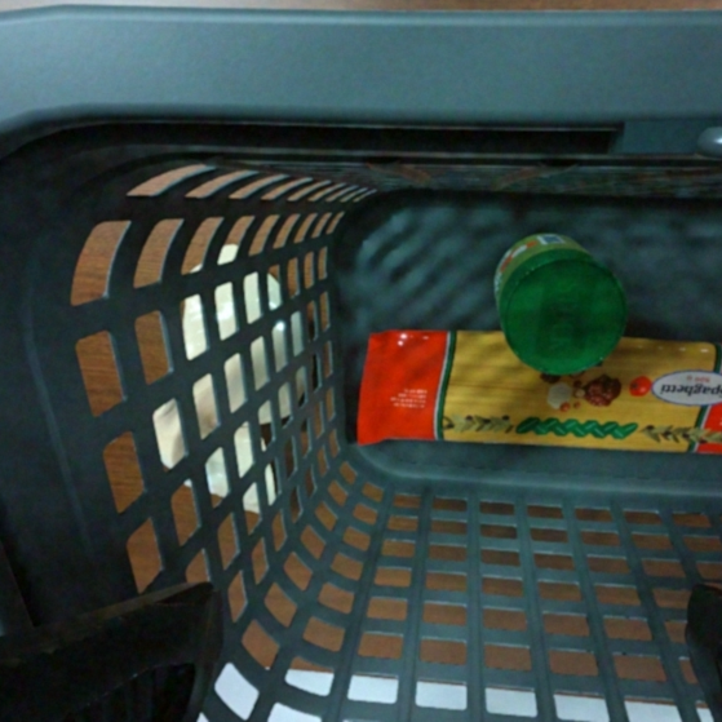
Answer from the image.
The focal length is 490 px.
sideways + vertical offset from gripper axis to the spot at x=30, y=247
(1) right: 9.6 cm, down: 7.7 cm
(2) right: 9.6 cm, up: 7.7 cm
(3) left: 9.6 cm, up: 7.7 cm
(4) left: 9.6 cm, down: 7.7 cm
3

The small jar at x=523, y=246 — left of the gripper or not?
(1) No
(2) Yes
1

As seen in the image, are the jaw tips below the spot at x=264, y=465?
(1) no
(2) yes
2

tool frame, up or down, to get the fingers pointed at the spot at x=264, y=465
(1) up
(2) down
2

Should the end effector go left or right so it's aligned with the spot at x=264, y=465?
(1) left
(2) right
1

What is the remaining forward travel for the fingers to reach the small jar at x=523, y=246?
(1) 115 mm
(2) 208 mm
2

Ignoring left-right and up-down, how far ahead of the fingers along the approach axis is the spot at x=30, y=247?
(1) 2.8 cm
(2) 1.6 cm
2

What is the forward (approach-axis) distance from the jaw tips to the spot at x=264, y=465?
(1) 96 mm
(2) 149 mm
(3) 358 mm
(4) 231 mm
2

